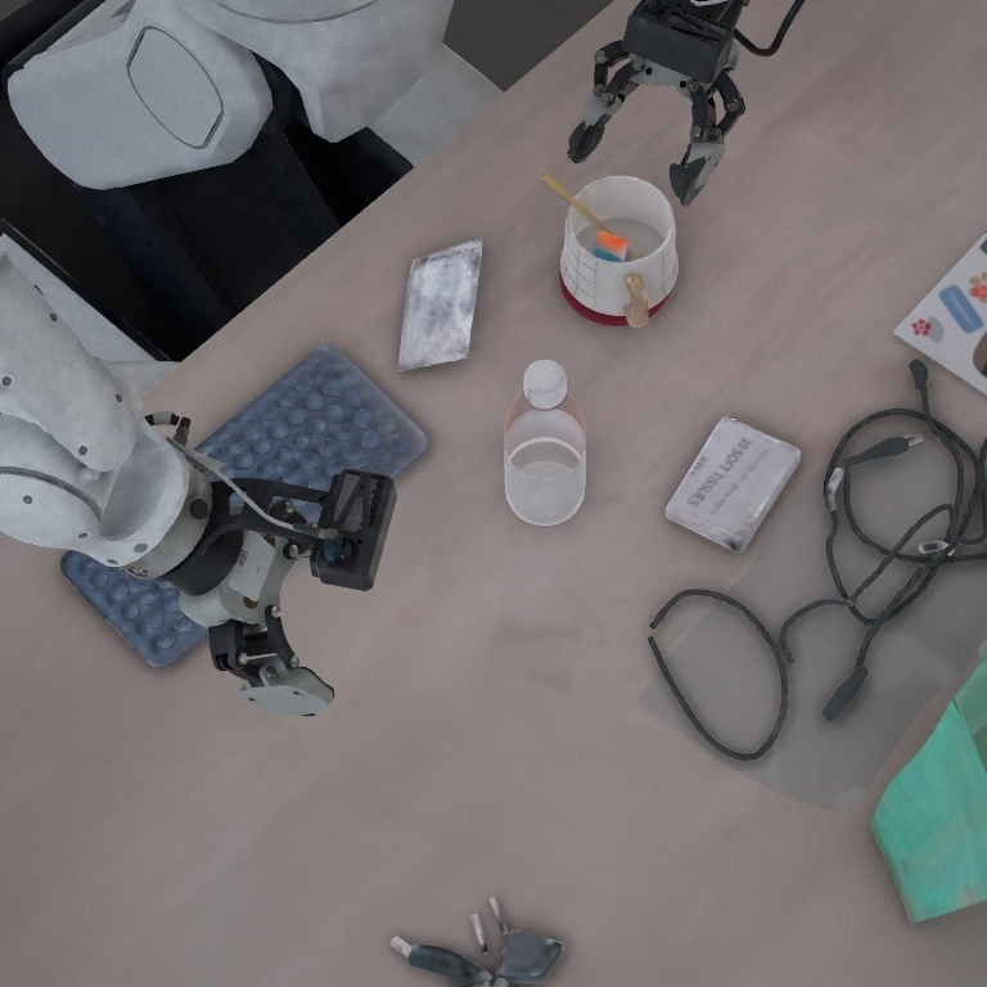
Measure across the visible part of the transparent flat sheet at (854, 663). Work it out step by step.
Physical size ~ 16.4 cm
Opposite edges: (741, 577), (918, 713)
Size in pixels = sqrt((918 - 741)**2 + (713 - 577)**2) = 223 px
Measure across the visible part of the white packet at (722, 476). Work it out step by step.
Physical size ~ 6.6 cm
Opposite edges: (695, 459), (770, 506)
Size in pixels = sqrt((770 - 695)**2 + (506 - 459)**2) = 89 px
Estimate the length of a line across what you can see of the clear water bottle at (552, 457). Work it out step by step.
Physical size ~ 5.8 cm
Opposite edges: (503, 457), (585, 457)
Size in pixels = 585 - 503 = 82 px
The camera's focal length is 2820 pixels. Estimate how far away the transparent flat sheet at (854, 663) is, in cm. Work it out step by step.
Depth = focal length * physical size / size in pixels = 2820 * 16.4 / 223 = 207.4 cm
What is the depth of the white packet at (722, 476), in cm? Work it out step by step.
Depth = focal length * physical size / size in pixels = 2820 * 6.6 / 89 = 209.1 cm
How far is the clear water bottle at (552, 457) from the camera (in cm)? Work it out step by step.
Depth = focal length * physical size / size in pixels = 2820 * 5.8 / 82 = 199.5 cm
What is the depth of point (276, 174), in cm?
264.3
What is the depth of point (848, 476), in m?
2.051
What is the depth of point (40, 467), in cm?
160.1
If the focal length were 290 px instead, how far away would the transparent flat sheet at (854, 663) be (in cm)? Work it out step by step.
Depth = focal length * physical size / size in pixels = 290 * 16.4 / 223 = 21.3 cm
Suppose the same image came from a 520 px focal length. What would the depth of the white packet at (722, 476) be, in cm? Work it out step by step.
Depth = focal length * physical size / size in pixels = 520 * 6.6 / 89 = 38.6 cm
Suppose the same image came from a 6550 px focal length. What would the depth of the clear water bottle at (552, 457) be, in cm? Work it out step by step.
Depth = focal length * physical size / size in pixels = 6550 * 5.8 / 82 = 463.3 cm
